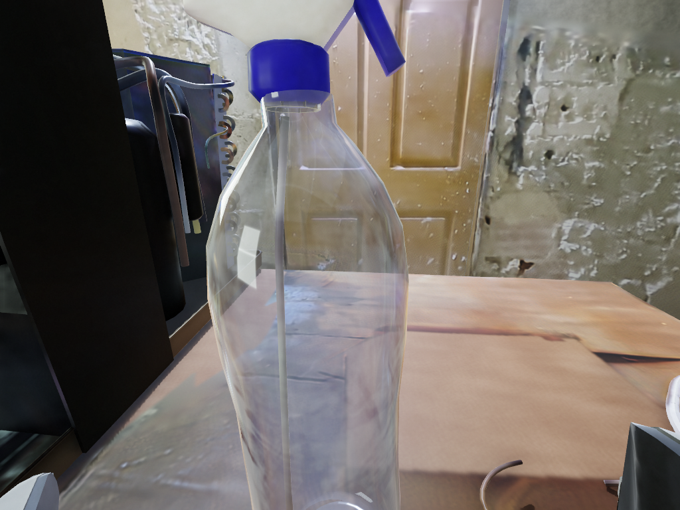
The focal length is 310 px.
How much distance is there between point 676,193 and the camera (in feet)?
4.05

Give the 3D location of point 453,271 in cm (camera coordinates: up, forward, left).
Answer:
(-7.6, 142.1, -53.0)

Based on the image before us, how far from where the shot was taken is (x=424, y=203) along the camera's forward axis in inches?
52.17

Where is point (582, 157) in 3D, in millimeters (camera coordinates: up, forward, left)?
(390, 1224, -971)

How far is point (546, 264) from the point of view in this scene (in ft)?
4.52

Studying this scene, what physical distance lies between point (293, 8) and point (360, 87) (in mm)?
1255

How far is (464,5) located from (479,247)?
92.3 cm

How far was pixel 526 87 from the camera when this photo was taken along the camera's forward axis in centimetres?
116.0

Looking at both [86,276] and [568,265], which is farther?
[568,265]

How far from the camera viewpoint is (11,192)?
17.6cm

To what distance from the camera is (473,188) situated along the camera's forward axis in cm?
129.5

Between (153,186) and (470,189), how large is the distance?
4.032 ft

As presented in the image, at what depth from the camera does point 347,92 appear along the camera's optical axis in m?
1.20

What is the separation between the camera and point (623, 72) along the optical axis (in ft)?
3.68

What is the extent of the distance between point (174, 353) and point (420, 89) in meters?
1.24

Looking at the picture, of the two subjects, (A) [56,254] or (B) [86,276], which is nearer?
(A) [56,254]

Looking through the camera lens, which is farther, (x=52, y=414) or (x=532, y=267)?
(x=532, y=267)

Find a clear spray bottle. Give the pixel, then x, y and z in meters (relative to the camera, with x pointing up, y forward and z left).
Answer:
[322, 232], at (0.007, 0.088, 0.005)
